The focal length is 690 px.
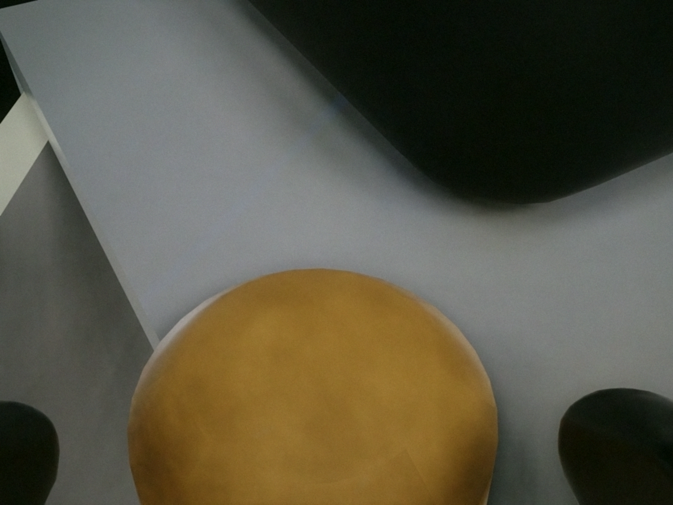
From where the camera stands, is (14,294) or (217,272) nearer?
(217,272)

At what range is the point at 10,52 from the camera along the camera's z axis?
0.219 m

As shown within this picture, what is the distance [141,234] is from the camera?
0.523ft

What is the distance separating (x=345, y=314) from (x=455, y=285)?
5.3cm

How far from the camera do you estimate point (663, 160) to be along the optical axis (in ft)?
0.587

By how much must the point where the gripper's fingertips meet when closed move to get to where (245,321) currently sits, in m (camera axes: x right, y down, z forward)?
(-0.009, -0.016, 0.001)

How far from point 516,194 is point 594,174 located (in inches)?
0.61

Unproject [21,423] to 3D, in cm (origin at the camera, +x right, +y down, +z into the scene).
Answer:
(-4.0, 2.2, 8.8)

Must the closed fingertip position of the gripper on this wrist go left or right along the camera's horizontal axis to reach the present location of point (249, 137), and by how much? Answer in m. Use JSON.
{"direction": "left", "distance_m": 0.019}

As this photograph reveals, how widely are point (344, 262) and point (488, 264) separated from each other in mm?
32

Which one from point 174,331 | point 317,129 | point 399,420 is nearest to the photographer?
point 399,420

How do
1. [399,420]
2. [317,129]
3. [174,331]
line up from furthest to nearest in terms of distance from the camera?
[317,129] → [174,331] → [399,420]

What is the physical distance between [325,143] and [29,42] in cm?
10.6

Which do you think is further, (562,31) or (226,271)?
(226,271)

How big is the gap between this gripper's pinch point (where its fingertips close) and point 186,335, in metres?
0.023

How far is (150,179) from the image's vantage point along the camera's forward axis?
0.566ft

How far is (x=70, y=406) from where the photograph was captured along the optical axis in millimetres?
244

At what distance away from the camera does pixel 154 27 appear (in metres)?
0.224

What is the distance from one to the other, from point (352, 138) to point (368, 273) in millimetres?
48

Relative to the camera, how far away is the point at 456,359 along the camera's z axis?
104 millimetres

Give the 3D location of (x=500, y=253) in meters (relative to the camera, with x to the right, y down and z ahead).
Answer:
(0.037, 0.000, 0.156)

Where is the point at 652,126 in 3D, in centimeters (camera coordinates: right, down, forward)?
(5.9, -2.4, 13.1)

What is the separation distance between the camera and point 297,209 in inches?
6.52

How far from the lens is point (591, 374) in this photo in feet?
0.440

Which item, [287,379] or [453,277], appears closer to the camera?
[287,379]

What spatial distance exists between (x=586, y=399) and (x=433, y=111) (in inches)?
2.44
